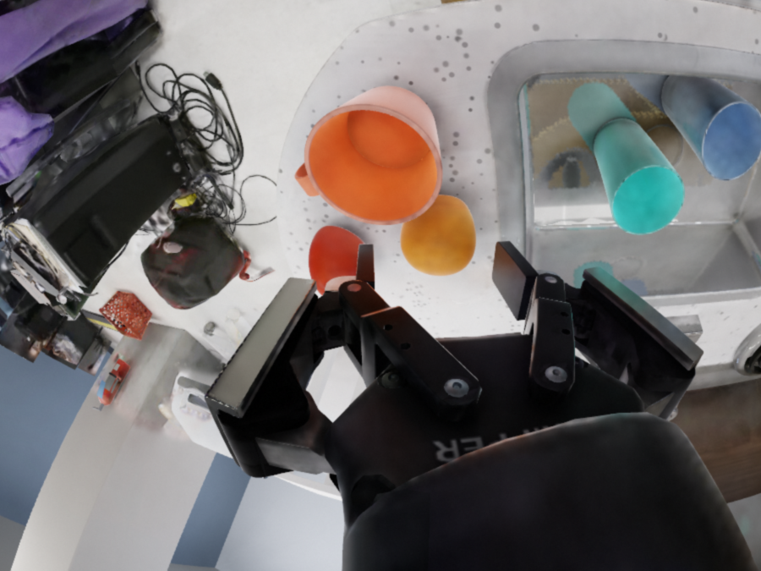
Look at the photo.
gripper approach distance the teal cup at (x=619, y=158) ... 0.013m
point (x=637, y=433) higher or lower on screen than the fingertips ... Lower
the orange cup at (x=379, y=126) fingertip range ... 0.068m
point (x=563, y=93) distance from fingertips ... 0.138m
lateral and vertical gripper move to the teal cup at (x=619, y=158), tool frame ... Right 0.110m and up 0.053m
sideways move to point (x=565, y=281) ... Right 0.112m
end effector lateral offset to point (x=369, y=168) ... Left 0.032m
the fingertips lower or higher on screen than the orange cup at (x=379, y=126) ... Lower
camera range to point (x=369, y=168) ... 0.180m
